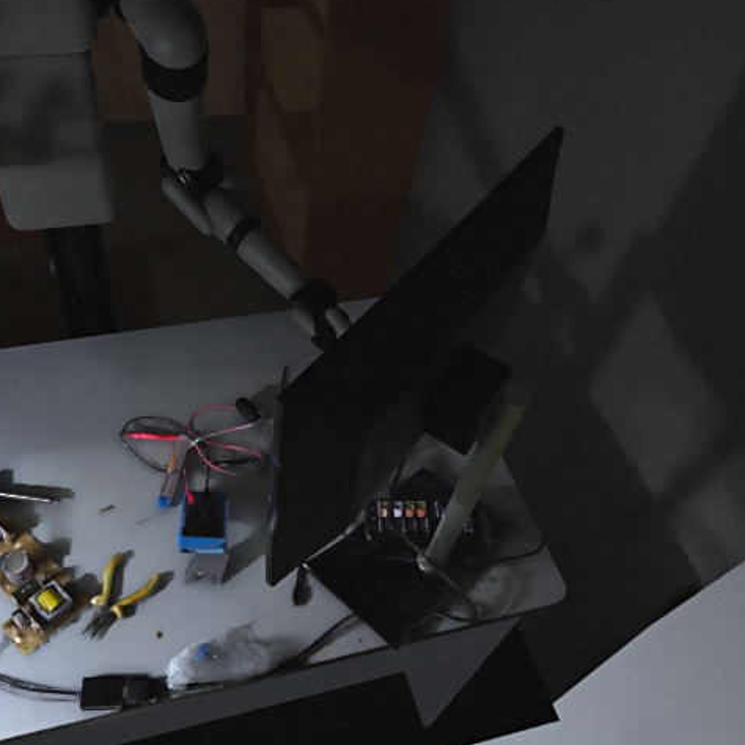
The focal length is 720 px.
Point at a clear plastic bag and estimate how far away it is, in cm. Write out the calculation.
Position in the image: (233, 648)
Edges: (165, 669), (255, 645)
Apparent size = √((255 − 165)² + (669 − 645)²) = 93 px
Real size ≈ 12.2 cm
Distance from the camera = focal length × real size / apparent size = 720 × 12.2 / 93 = 94.5 cm
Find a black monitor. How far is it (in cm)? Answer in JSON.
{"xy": [414, 368], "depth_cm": 66.4}
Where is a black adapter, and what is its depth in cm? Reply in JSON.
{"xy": [102, 687], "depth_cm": 91.9}
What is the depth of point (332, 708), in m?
1.683
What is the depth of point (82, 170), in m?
1.086
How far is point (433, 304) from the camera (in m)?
0.669
